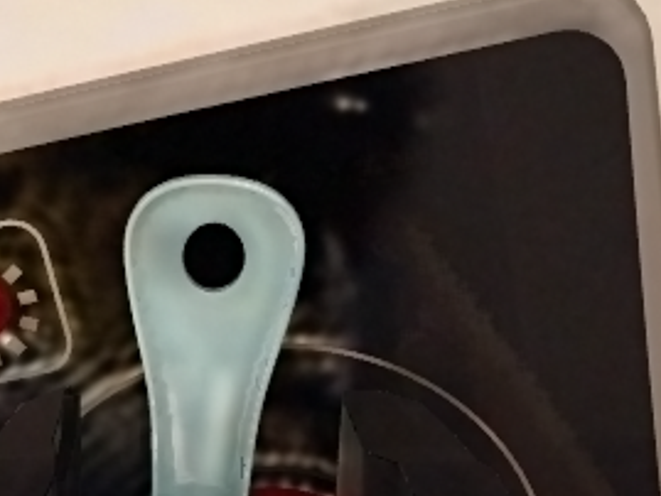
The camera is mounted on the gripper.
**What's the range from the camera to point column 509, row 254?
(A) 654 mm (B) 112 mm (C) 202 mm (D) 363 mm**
(C)

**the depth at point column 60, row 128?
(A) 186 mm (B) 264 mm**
(A)

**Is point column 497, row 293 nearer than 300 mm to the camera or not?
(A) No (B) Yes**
(B)

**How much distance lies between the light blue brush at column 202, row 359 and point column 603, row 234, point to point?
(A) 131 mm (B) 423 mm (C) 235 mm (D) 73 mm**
(D)

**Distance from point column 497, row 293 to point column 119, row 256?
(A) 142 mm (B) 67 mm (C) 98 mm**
(B)

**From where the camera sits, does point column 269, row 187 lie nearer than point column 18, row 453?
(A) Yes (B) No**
(B)

